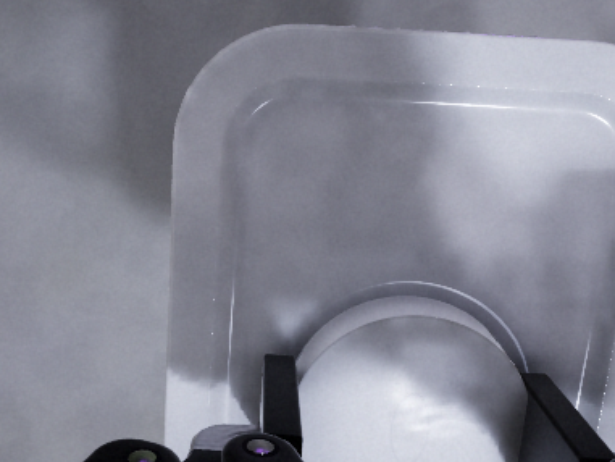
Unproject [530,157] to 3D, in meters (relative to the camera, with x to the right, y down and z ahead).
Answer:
(0.045, -0.015, 0.156)

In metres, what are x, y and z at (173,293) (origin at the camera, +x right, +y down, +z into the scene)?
(-0.029, 0.013, 0.158)

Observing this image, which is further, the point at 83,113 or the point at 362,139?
the point at 83,113

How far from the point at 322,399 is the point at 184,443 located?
0.116 ft

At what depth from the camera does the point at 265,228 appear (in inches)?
6.19

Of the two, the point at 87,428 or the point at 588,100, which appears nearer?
the point at 588,100

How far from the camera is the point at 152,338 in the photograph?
1.276ft

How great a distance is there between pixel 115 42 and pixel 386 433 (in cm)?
27.4

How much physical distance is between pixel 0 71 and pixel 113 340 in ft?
0.49

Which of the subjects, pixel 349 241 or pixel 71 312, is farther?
pixel 71 312

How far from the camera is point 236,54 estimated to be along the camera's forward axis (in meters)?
0.15

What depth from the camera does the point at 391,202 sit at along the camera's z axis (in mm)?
157

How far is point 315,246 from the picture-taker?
158mm

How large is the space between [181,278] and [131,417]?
0.27 m

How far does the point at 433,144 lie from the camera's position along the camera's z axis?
154 mm

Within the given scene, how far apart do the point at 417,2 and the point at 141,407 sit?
250 mm

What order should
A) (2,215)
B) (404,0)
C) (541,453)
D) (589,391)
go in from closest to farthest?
(541,453), (589,391), (404,0), (2,215)

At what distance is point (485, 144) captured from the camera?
0.507ft

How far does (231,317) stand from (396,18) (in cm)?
23.8

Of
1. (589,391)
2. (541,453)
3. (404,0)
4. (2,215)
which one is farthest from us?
(2,215)

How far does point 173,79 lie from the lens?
36.8 centimetres

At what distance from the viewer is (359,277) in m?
0.16

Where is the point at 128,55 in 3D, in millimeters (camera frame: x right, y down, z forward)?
(-89, -87, 367)
